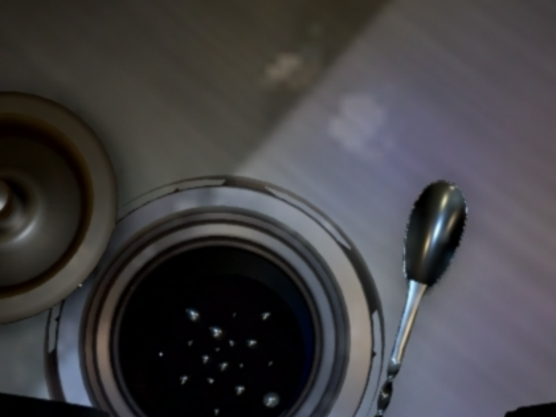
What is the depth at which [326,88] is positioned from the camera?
31.3 centimetres

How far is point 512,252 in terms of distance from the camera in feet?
0.970

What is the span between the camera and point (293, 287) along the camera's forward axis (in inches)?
12.19

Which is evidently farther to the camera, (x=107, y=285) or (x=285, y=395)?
(x=285, y=395)

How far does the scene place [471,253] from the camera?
0.296m

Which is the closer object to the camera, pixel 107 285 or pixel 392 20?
pixel 107 285

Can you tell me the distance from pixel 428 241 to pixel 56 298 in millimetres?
128

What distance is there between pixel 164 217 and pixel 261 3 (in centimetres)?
9.2

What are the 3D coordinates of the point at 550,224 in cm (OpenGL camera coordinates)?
(9.6, -0.6, -29.8)

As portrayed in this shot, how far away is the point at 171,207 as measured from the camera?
299 millimetres

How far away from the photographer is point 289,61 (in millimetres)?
316

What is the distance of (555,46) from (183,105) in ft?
0.465

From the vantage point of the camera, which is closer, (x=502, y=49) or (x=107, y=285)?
(x=107, y=285)

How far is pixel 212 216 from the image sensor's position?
30.1 centimetres

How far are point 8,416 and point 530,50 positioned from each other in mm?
289

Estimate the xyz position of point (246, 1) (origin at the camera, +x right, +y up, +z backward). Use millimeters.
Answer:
(-12, 79, -322)

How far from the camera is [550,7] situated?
322mm
